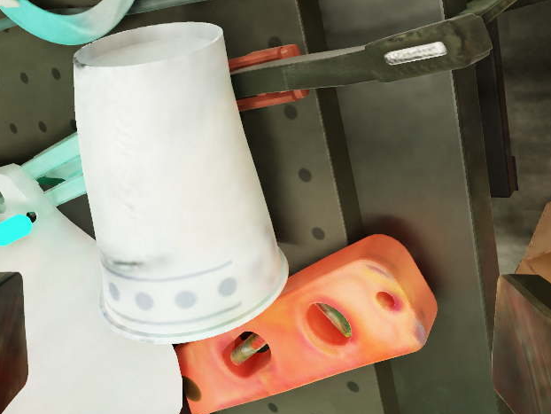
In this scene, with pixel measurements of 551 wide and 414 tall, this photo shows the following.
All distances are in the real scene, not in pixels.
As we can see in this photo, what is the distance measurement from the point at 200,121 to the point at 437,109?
0.082 m

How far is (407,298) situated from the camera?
235mm

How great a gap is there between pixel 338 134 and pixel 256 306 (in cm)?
7.1

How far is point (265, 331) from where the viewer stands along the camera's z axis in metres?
0.284

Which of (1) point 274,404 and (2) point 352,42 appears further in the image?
(1) point 274,404

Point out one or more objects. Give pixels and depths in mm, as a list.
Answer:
- paper cup [158,160]: 207 mm

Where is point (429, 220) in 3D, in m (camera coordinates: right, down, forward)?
(0.058, 0.005, 0.251)

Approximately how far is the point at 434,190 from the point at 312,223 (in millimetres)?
51

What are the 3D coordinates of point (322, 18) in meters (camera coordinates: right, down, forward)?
(0.017, -0.067, 0.236)

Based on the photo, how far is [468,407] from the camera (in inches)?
11.13

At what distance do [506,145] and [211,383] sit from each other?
0.714 metres

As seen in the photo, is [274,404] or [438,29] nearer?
[438,29]

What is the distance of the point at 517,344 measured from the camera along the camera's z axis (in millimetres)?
112

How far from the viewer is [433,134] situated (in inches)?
9.19

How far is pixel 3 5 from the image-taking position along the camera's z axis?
29.0cm

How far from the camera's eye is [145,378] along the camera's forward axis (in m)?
0.304

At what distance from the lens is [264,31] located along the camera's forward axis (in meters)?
0.237

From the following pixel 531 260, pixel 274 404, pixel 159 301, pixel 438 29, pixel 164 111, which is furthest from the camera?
pixel 531 260
